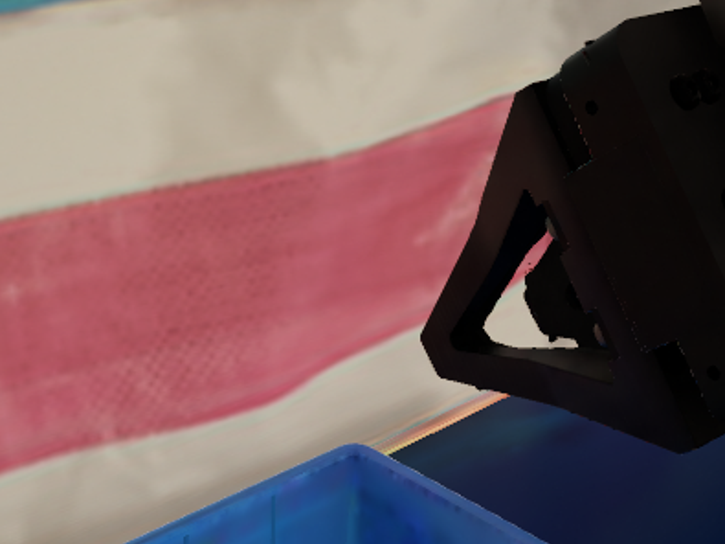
I need the actual distance from point x=432, y=537 to point x=303, y=528, not the on-screen one.
a: 14 mm
b: 34 mm
c: 22 mm
d: 53 mm
b
Depth to point x=714, y=39, please.
a: 397 mm
b: 232 mm
c: 1159 mm
d: 678 mm
b
What's the camera-distance offset of point x=386, y=506 beyond point x=678, y=432?
a: 75 mm
b: 27 mm
c: 45 mm
d: 125 mm
d
For this image, determine the depth of point x=432, y=537.
a: 178 mm
b: 353 mm
c: 1390 mm
d: 700 mm
b
